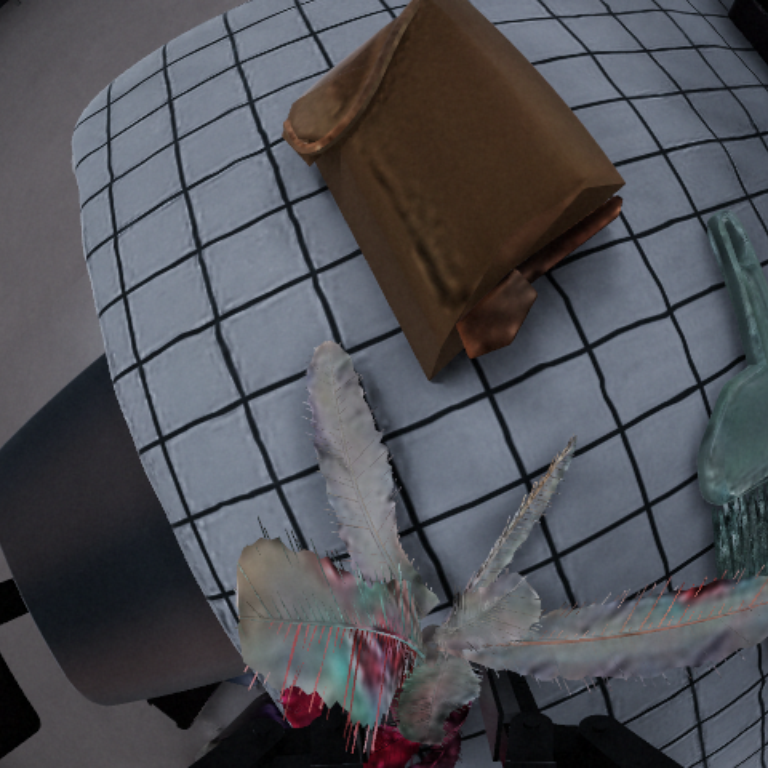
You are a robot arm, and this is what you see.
Q1. Which way, and how far, should the hand shift sideways to be centered on the green hand brush?
1) left by 6.3 inches
2) right by 6.3 inches
A1. 2

Q2. Report the distance the green hand brush lies ahead of the fingertips along the gripper's heading.
1) 0.9 inches
2) 0.5 inches
3) 0.2 inches
A2. 1

Q3. Under 5 inches from my fingertips to the spot at pixel x=367, y=194?
1) No
2) Yes
A3. 1

Q4. Along the gripper's pointing direction, how far is the fingertip plane from the spot at pixel x=332, y=359?
1) 1.6 inches
2) 0.7 inches
3) 0.2 inches
4) 0.3 inches
A4. 2

Q5. how far left right up down to get on the spot at pixel x=332, y=359
1) left by 1.4 inches, up by 4.6 inches
2) right by 1.4 inches, up by 4.6 inches
3) right by 1.4 inches, down by 4.6 inches
4) left by 1.4 inches, down by 4.6 inches
A5. 1

